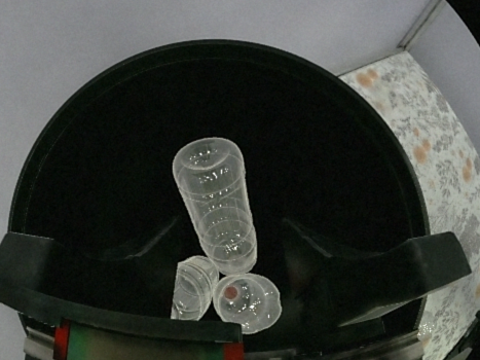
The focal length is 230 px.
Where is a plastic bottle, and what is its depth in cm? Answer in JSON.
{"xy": [221, 168], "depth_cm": 17.0}
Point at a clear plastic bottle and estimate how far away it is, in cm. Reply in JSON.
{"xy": [234, 291], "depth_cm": 19.8}
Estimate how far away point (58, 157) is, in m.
0.114
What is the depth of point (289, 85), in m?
0.128
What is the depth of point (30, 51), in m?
0.115
